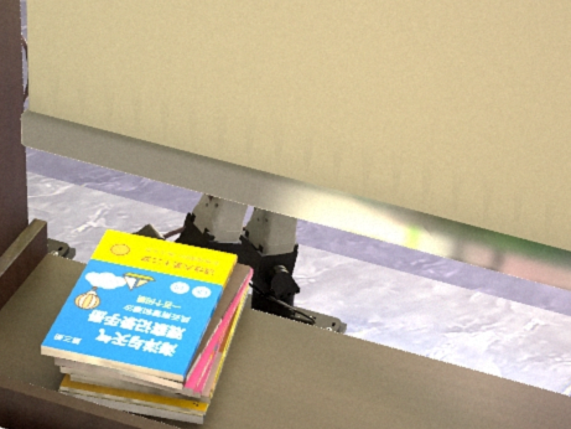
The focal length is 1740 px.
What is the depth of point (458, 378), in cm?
204.2
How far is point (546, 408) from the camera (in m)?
2.008
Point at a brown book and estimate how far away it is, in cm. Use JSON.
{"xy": [226, 298], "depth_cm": 205.1}
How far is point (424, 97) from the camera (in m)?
1.430
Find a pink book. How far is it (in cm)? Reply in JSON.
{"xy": [191, 389], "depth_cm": 192.8}
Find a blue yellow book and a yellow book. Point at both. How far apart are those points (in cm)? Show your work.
Blue yellow book: at (141, 293), depth ≈ 203.2 cm
Yellow book: at (167, 402), depth ≈ 194.8 cm
Offset across the image ≈ 12.1 cm
Depth offset = 203.2 - 194.8 = 8.4 cm
Straight-line distance = sqrt(offset across the image^2 + depth offset^2) = sqrt(12.1^2 + 8.4^2) = 14.7 cm
